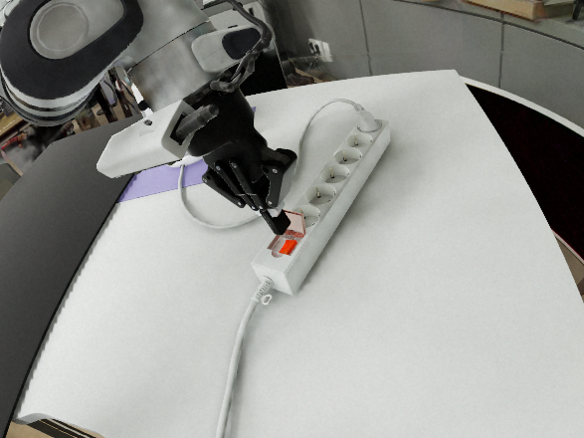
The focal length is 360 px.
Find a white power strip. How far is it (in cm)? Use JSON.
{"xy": [306, 232], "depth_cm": 40.8}
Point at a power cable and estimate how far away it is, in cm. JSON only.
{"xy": [226, 409], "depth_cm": 29.9}
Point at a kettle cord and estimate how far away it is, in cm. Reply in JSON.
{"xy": [244, 221], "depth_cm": 49.6}
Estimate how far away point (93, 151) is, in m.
0.81
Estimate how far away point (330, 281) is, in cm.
40.5
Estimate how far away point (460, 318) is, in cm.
33.9
